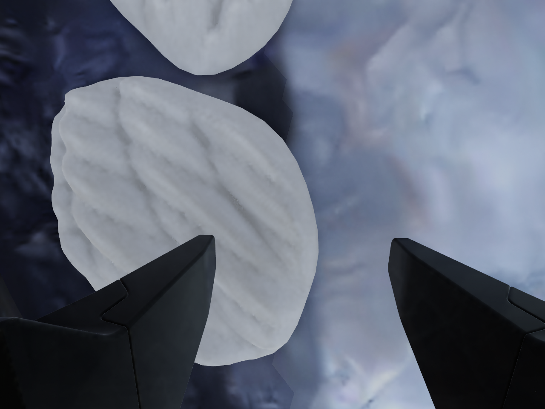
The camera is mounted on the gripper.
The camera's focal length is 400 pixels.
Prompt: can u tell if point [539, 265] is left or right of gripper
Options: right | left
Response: right

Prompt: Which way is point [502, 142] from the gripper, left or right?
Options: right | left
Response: right

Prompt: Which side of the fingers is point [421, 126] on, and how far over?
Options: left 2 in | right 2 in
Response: right 2 in

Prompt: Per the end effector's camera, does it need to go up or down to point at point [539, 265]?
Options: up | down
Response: down

